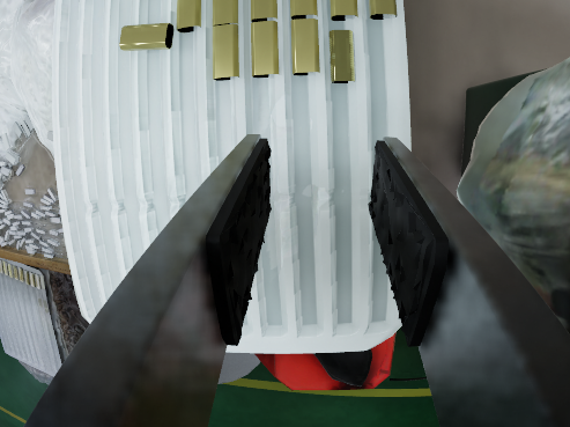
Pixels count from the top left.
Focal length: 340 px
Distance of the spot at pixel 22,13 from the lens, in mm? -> 327mm
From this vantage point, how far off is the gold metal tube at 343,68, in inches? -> 8.5in
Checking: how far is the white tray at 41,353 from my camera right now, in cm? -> 85.4cm
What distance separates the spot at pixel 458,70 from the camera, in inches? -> 16.7in
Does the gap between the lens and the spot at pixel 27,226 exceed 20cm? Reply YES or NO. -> YES
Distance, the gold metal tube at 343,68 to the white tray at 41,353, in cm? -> 119.1cm
